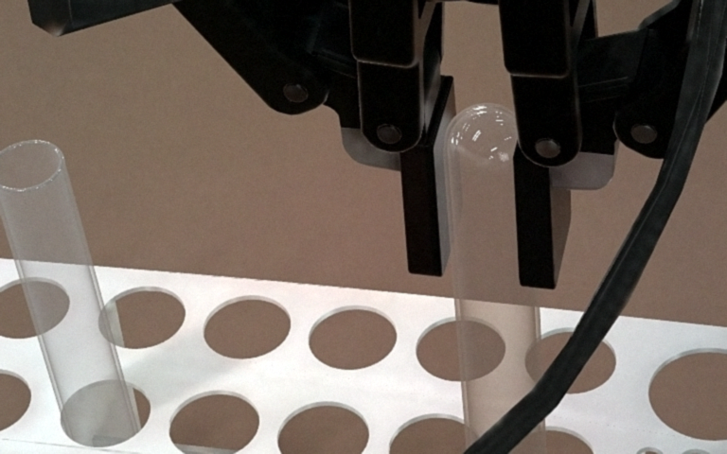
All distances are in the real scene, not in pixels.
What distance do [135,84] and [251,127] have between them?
0.161ft

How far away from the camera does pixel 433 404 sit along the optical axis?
0.636 metres

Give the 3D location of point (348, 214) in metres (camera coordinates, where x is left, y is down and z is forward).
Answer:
(0.005, -0.004, 0.830)

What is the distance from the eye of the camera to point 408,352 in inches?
25.53

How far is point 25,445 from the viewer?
637mm

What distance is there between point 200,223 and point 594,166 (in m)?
0.361

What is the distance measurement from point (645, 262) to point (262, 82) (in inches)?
3.80

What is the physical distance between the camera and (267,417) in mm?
636

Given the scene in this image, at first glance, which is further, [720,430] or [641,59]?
[720,430]

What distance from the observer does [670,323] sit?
2.131ft

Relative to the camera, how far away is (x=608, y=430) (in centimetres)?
62.5

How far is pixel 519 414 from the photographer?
0.407m

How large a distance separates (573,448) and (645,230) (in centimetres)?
33.6

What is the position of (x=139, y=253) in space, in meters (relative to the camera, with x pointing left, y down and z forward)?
(0.073, 0.009, 0.824)

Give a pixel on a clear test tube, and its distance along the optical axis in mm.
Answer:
[67,278], 601 mm

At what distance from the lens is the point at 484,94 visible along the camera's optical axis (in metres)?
0.868

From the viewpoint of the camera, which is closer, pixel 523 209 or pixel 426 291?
pixel 523 209

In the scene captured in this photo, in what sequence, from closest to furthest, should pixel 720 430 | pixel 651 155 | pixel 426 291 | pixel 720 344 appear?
pixel 651 155
pixel 720 344
pixel 720 430
pixel 426 291
